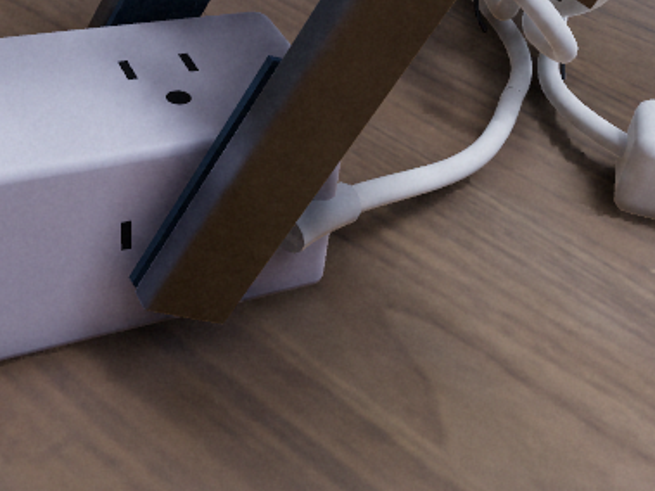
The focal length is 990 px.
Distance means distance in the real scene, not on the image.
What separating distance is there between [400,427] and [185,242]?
5.7cm

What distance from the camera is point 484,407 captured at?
0.206 metres

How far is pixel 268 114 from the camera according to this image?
0.172m

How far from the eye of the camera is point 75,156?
178 mm

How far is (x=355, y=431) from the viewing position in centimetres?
19.7

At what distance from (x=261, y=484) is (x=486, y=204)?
108 mm

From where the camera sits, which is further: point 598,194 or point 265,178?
point 598,194

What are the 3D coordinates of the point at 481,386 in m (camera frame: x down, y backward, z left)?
(0.030, -0.210, -0.033)

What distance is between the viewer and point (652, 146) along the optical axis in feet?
0.817

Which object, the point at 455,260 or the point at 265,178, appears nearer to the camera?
the point at 265,178

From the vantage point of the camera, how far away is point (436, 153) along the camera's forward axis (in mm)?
275

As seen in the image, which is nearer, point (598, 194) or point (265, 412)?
point (265, 412)

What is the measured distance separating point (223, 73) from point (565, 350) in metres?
0.097

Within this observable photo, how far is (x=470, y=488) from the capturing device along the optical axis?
0.189 m

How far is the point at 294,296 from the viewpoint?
0.225 meters

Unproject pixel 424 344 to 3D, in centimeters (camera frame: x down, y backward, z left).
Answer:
(2.2, -21.8, -2.1)

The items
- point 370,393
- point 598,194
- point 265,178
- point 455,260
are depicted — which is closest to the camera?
point 265,178

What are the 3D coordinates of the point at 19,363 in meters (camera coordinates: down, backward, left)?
(0.024, -0.200, 0.061)

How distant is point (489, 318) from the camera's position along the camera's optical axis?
0.227 meters

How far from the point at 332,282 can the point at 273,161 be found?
0.058 meters

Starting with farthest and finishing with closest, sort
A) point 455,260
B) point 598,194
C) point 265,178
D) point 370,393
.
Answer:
point 598,194 → point 455,260 → point 370,393 → point 265,178

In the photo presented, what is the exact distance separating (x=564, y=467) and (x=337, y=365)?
5.1 centimetres
